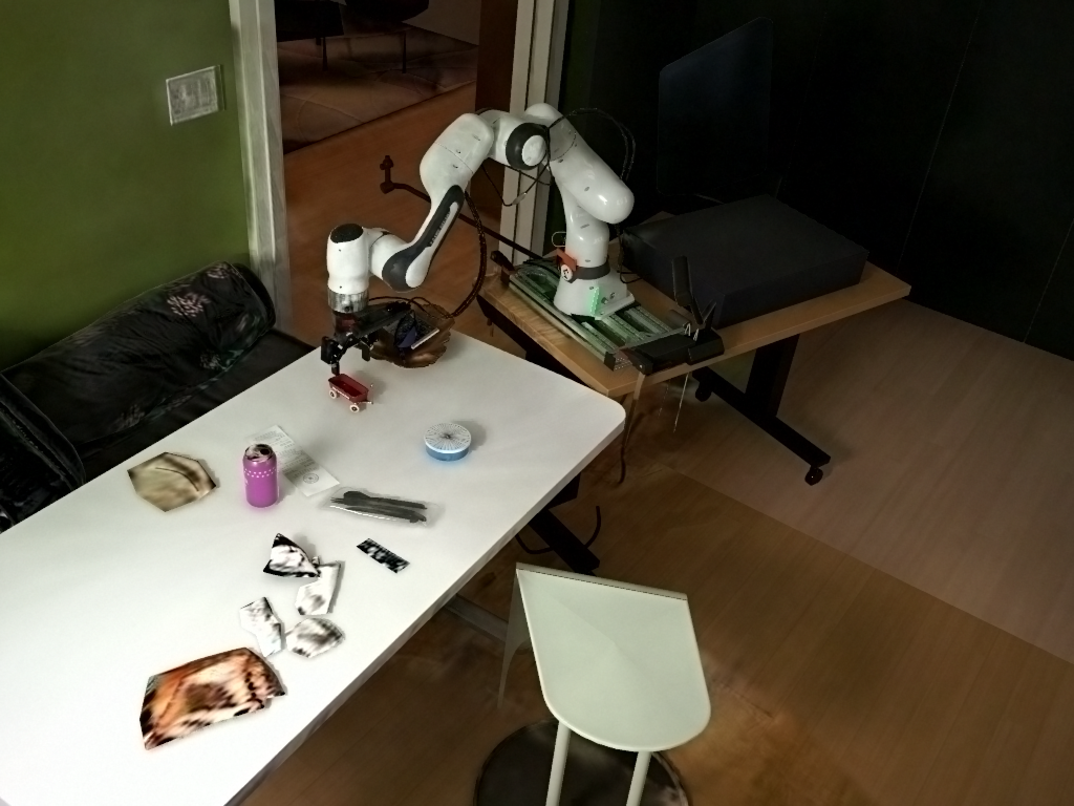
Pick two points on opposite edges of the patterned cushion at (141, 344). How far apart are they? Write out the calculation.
Physical span ≈ 28.1 cm
Edge pixels: (119, 305), (170, 396)
Span in pixels = sqrt((170 - 119)^2 + (396 - 305)^2) = 104 px
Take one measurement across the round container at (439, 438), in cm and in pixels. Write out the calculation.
Physical span ≈ 10.4 cm
Edge pixels: (423, 438), (470, 438)
Span in pixels = 470 - 423 = 47 px
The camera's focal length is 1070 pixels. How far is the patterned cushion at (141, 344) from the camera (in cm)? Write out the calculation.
Depth = focal length * physical span / span in pixels = 1070 * 28.1 / 104 = 289.1 cm
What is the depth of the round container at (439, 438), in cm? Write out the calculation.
Depth = focal length * physical span / span in pixels = 1070 * 10.4 / 47 = 236.8 cm
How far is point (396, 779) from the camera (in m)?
2.531
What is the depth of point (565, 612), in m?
2.216
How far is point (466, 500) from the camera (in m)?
2.251
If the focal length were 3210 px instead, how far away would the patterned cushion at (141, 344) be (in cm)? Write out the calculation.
Depth = focal length * physical span / span in pixels = 3210 * 28.1 / 104 = 867.3 cm
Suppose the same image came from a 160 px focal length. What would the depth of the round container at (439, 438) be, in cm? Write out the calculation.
Depth = focal length * physical span / span in pixels = 160 * 10.4 / 47 = 35.4 cm
